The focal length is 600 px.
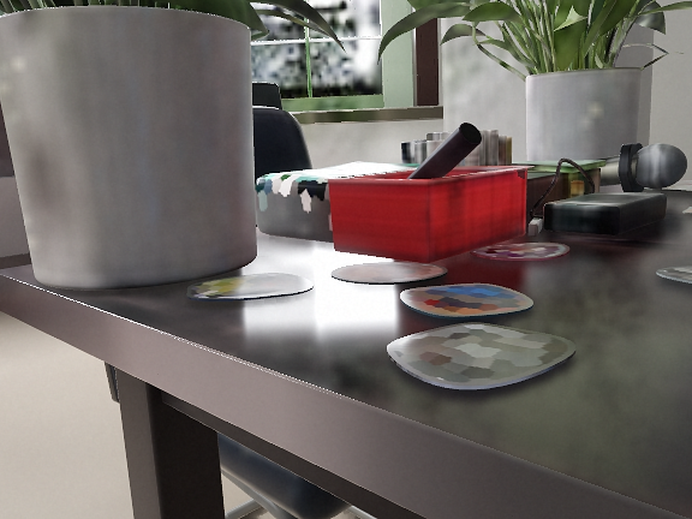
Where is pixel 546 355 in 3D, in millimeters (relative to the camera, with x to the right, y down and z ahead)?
(72, 34, 219)

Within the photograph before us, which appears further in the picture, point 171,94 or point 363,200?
point 363,200

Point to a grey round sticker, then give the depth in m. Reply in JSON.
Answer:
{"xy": [508, 350], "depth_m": 0.225}

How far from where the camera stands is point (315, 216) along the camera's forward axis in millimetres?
476

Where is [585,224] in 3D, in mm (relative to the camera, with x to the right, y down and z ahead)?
(187, -28, 473)

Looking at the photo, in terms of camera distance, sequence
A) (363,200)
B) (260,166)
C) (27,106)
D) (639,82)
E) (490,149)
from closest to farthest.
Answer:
1. (27,106)
2. (363,200)
3. (490,149)
4. (639,82)
5. (260,166)

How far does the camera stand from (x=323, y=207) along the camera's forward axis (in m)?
0.467

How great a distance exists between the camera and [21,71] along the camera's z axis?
0.334 m

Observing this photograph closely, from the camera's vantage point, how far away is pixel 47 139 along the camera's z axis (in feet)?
1.110

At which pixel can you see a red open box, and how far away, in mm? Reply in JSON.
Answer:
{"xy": [473, 196], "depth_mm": 419}

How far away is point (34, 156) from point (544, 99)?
0.717 meters

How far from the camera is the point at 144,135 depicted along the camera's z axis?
1.112 feet

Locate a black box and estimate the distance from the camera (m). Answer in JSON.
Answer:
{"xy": [582, 218], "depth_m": 0.475}

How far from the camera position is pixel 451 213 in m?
0.400

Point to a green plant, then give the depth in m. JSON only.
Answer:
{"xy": [147, 172], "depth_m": 0.343}

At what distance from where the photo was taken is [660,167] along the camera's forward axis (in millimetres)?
702

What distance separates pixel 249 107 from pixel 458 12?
0.730m

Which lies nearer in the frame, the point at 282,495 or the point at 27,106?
the point at 27,106

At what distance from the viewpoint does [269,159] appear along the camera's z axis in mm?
1042

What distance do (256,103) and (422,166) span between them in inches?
32.71

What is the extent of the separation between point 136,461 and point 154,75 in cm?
29.6
